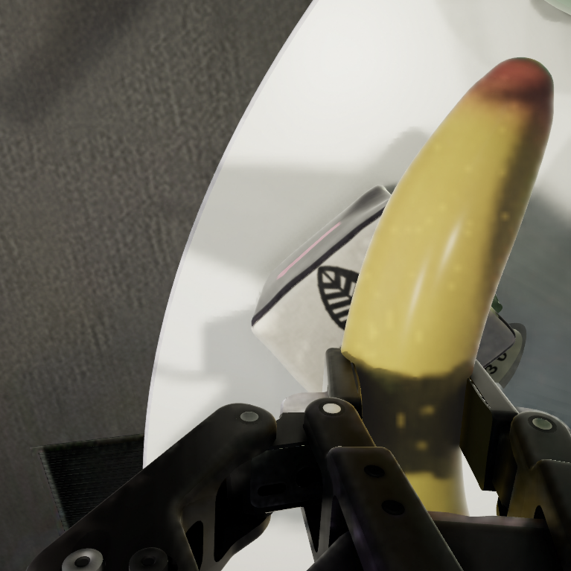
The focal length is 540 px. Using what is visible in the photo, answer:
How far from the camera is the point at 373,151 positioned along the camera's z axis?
0.867ft

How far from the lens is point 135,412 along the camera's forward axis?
1.16 metres

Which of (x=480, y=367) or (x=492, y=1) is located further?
(x=492, y=1)

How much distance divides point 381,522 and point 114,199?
102.6 cm

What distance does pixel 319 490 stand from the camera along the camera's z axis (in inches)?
4.68

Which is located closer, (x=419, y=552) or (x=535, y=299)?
(x=419, y=552)

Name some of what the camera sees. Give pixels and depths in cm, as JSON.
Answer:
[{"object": "yellow banana", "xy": [399, 360], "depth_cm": 14.0}]

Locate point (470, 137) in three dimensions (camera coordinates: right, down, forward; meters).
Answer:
(0.046, -0.037, 0.134)

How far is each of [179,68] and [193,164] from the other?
0.550 feet

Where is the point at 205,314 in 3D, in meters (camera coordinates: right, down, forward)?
(-0.043, 0.016, 0.293)

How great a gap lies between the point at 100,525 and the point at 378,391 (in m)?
0.08

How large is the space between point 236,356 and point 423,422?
0.553 feet

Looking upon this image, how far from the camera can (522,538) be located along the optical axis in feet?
0.29

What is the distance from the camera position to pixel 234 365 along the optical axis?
30.1 cm

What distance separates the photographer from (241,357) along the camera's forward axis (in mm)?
299

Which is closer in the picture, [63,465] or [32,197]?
[32,197]

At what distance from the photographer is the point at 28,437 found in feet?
3.89

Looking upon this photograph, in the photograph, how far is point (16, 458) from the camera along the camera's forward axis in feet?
3.95
